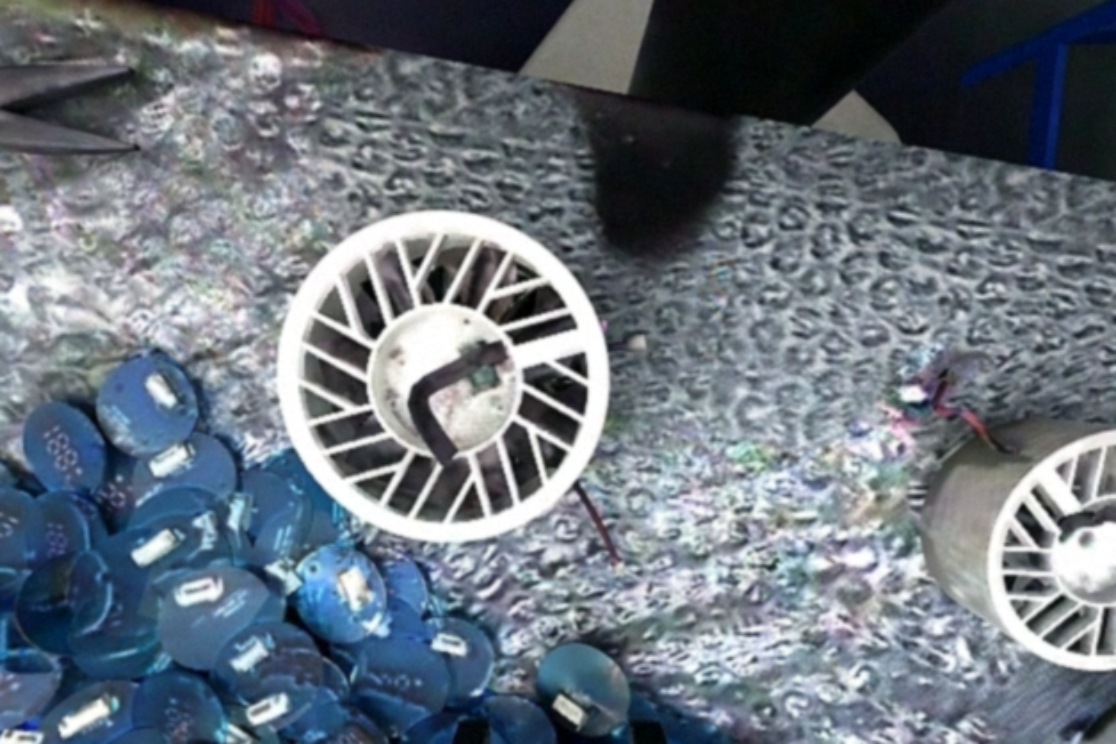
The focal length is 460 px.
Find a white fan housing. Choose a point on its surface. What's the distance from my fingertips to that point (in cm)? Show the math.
Where the fingertips would meet: pixel (559, 738), depth ≈ 13.1 cm
White fan housing: pixel (420, 369), depth ≈ 11.0 cm
Forward = object depth - fingertip depth = 11.0 - 13.1 = -2.1 cm
Right of the fingertips ≈ -3.3 cm
Down from the fingertips ≈ -10.4 cm
Total distance = sqrt(forward^2 + right^2 + down^2) = sqrt((-2.1)^2 + (-3.3)^2 + (-10.4)^2) = 11.1 cm
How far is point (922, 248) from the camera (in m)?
0.153
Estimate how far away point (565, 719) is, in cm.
16.7
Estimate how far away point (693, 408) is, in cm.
15.9
